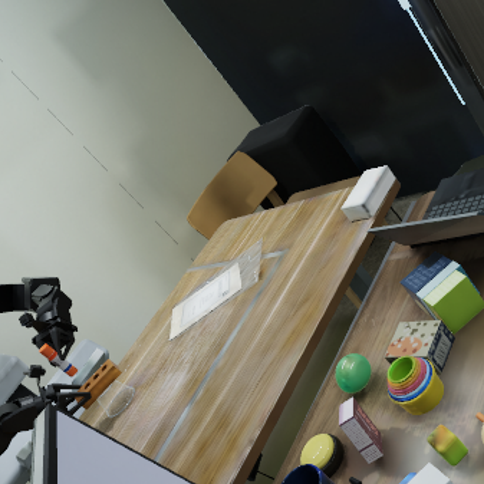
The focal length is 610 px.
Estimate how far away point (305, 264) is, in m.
1.450
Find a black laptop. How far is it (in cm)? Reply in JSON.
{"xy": [477, 214], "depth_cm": 99.1}
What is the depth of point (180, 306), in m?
1.711
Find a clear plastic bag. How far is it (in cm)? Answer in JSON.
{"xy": [184, 315], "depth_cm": 165.0}
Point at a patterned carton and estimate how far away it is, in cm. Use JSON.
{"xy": [420, 345], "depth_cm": 102.6}
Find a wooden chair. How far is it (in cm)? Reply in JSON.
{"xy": [231, 183], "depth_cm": 284.2}
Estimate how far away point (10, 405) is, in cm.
141.1
